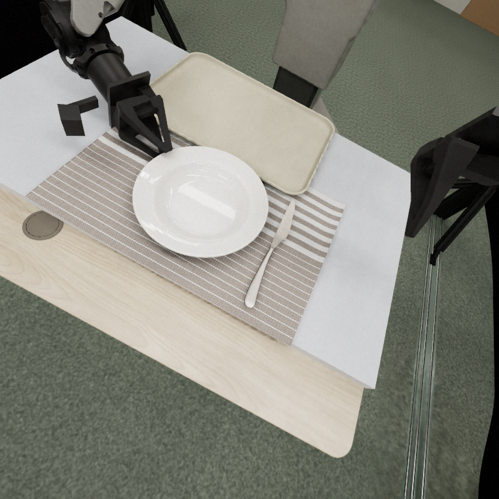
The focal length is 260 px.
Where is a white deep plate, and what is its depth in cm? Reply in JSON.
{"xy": [196, 180], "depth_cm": 44.5}
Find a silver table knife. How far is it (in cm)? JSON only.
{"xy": [251, 295], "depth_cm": 38.4}
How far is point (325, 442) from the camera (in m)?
0.352
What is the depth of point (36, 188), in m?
0.384
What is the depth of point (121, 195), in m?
0.412
